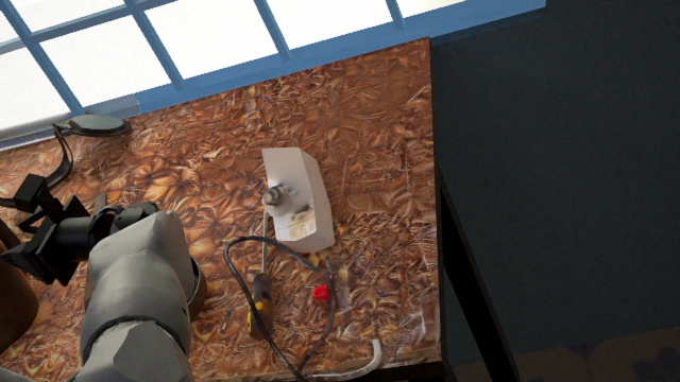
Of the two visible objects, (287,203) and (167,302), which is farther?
(287,203)

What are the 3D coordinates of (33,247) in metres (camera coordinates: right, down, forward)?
(-0.386, 0.072, 1.206)

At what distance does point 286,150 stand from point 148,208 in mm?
290

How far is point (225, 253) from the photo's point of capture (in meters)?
1.127

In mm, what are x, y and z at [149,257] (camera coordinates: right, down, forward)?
(-202, 70, 1012)

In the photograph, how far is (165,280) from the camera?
96.3 centimetres

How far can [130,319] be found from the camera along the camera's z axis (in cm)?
110.0

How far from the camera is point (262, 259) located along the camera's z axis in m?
1.277

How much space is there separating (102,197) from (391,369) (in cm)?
64.4

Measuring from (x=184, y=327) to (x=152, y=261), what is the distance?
0.378 feet

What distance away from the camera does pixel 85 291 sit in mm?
1374

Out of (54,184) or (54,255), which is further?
(54,184)

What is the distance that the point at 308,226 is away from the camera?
1.268 m

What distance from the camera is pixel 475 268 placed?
182.7cm

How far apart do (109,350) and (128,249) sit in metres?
0.256

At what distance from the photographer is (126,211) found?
117.4 centimetres

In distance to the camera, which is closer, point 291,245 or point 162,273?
point 162,273

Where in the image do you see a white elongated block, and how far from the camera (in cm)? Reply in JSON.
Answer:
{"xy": [282, 201], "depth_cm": 129.2}
